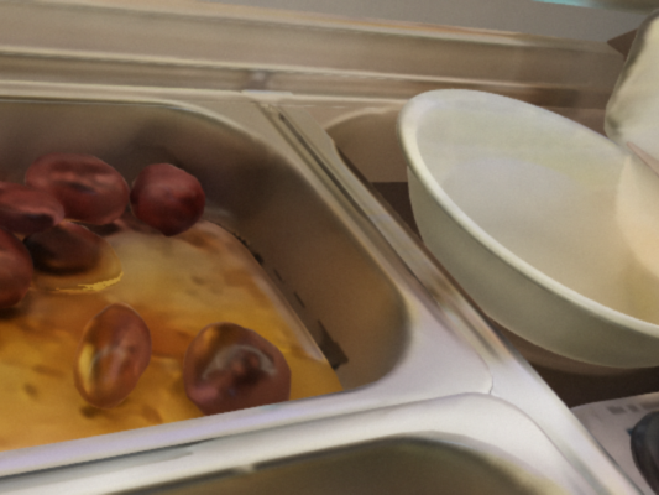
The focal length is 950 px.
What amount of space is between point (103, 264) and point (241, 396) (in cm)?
12.1

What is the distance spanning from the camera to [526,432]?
1.330ft

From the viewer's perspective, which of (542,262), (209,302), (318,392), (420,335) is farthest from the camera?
(542,262)

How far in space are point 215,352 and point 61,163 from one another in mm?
149

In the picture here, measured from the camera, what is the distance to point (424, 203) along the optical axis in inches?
21.79

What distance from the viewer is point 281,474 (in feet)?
1.144

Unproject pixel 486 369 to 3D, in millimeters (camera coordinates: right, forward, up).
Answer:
(73, 438, -56)

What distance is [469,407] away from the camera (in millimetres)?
407

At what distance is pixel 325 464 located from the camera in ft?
1.179

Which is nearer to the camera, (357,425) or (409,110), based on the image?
(357,425)

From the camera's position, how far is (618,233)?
68.9 cm

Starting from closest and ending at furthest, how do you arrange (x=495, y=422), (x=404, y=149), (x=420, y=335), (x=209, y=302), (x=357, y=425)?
1. (x=357, y=425)
2. (x=495, y=422)
3. (x=420, y=335)
4. (x=209, y=302)
5. (x=404, y=149)

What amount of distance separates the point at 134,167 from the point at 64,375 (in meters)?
0.164

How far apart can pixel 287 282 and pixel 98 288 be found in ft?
0.348

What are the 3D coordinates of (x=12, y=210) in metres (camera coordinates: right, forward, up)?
(-0.157, 0.471, 0.018)

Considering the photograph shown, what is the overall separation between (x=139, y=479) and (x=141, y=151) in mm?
275

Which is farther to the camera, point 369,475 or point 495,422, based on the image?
point 495,422

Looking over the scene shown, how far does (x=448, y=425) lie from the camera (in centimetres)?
39.3

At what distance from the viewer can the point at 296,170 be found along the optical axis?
1.766ft

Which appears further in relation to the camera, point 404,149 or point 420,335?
point 404,149

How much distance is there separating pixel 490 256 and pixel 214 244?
16.1 cm

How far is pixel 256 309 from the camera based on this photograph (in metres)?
0.516

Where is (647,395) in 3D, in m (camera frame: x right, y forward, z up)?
(0.182, 0.541, -0.084)
